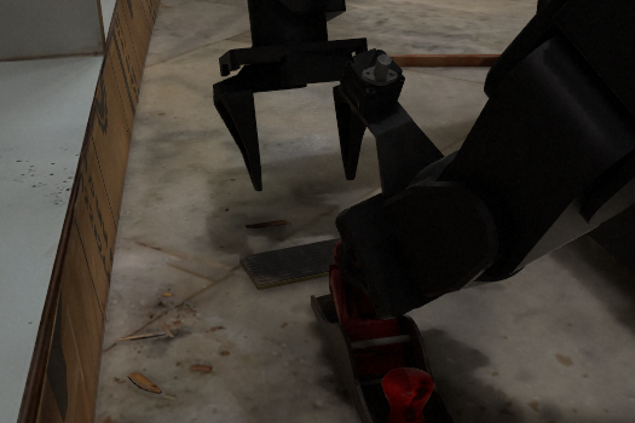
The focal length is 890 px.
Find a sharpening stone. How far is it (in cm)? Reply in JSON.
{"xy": [295, 262], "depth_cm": 70.1}
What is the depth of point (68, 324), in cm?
48.0
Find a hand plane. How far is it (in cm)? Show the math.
Position in the image: (387, 407)
Endpoints: (345, 386), (426, 351)
Span in pixels = sqrt((426 - 345)**2 + (386 - 351)**2) = 88 px
Actual span ~ 5.5 cm
Depth = focal length * actual span / span in pixels = 890 * 5.5 / 88 = 55.6 cm
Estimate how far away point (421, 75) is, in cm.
113.3
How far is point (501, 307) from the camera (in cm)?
64.7
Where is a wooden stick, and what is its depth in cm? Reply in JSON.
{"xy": [420, 63], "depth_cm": 115.9}
